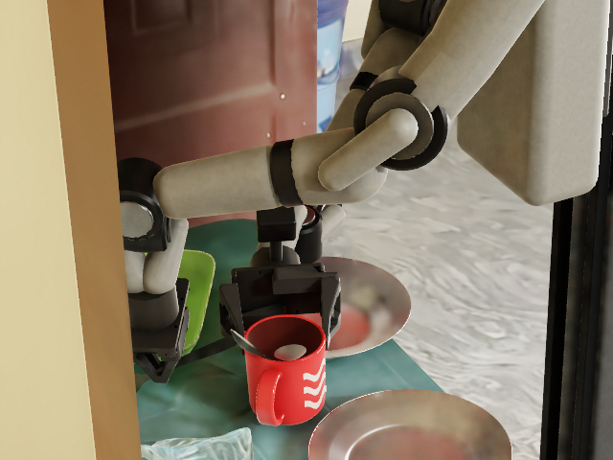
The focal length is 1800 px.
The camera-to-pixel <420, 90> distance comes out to 163 cm.
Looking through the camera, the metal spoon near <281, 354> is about 183 cm away.
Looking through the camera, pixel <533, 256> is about 345 cm away.
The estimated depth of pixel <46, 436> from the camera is 142 cm.
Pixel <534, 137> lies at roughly 185 cm from the camera.
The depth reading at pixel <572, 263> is 206 cm.
